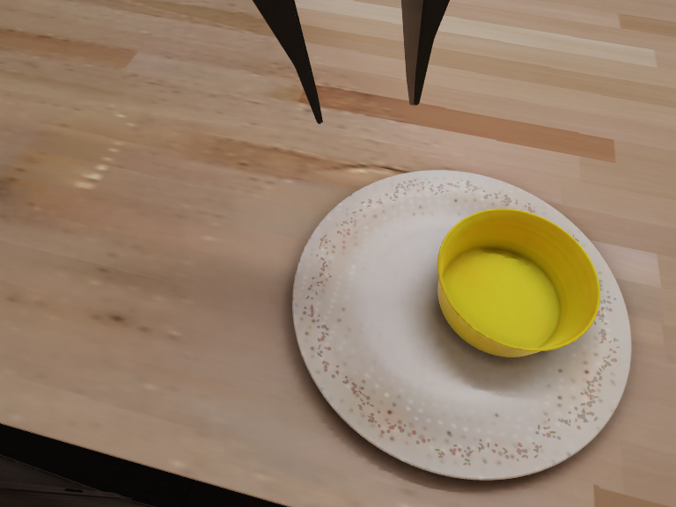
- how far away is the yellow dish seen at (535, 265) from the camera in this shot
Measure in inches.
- 14.5 in
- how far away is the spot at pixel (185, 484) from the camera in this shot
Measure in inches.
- 38.6 in
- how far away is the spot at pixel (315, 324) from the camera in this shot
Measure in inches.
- 13.1 in
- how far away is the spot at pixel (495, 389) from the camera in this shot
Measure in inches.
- 12.7 in
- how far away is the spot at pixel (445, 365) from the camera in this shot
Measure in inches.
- 13.0 in
